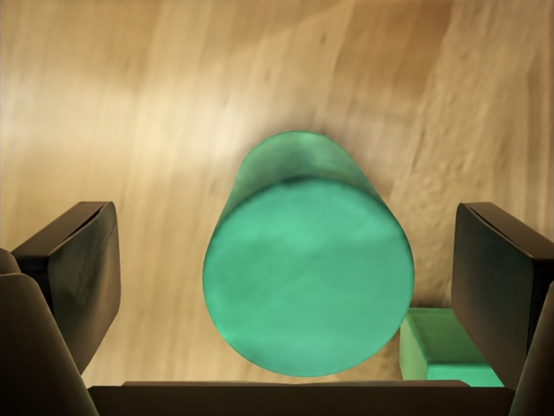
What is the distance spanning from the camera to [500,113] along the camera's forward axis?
0.18 m

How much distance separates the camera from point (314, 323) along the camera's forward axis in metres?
0.12

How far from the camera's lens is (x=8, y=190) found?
0.19 meters

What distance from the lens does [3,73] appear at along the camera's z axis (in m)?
0.18

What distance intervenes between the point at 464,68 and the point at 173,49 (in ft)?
0.27

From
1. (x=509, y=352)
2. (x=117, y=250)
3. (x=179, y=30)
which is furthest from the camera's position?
(x=179, y=30)

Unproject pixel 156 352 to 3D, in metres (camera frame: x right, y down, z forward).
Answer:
(-0.038, 0.045, 0.198)

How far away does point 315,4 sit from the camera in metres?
0.17

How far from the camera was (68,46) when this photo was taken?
6.95 inches

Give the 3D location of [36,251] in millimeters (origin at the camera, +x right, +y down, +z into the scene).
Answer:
(-33, 6, 87)

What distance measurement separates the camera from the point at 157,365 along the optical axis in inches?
7.84

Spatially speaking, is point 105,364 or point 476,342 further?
point 105,364

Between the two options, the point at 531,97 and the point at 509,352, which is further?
the point at 531,97

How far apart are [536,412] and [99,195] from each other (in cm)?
16.6

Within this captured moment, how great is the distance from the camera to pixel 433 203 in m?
0.19

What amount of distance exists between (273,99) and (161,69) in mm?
32

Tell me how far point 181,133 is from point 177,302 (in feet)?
0.17

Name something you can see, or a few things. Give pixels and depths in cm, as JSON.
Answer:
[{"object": "green cylinder block", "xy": [307, 239], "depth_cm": 11.2}]
